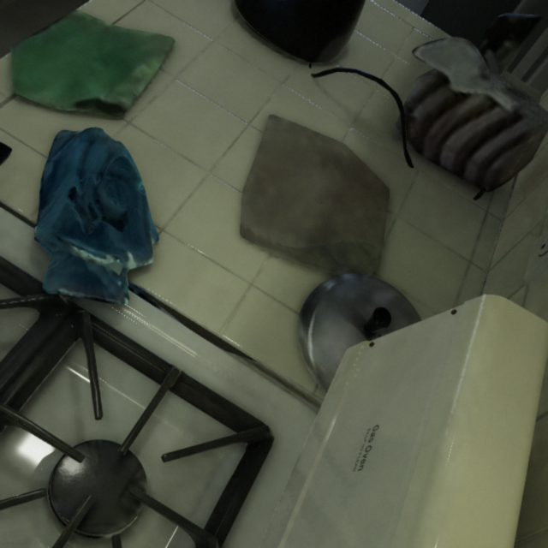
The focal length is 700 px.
Query: Could you check if the burner grate at x=85, y=327 is closer to the camera than 300 mm? Reply YES or NO.
Result: NO
Query: How far apart, point to point, are the blue cloth at x=99, y=185 and the burner grate at x=85, y=327?
Result: roughly 146 mm
Query: In the actual world, the spot at x=186, y=463 is how far from the green cloth at x=58, y=74?
Result: roughly 464 mm
Query: distance camera the spot at x=438, y=90
Result: roughly 915 mm
